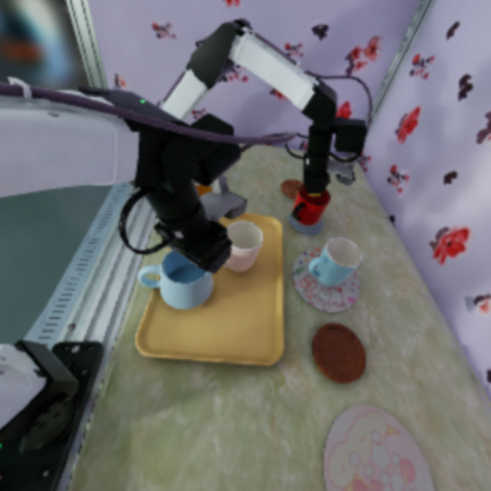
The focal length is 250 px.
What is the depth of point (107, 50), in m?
0.83
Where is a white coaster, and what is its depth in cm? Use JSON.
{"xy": [378, 465], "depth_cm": 40.1}
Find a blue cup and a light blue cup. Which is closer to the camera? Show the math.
Blue cup: pixel (181, 294), depth ≈ 46.1 cm
Light blue cup: pixel (343, 261), depth ≈ 62.2 cm
Comparison: 46.1 < 62.2
Closer: blue cup
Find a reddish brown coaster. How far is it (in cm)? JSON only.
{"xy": [348, 368], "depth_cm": 48.6}
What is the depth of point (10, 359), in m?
0.24
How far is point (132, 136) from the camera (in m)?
0.19
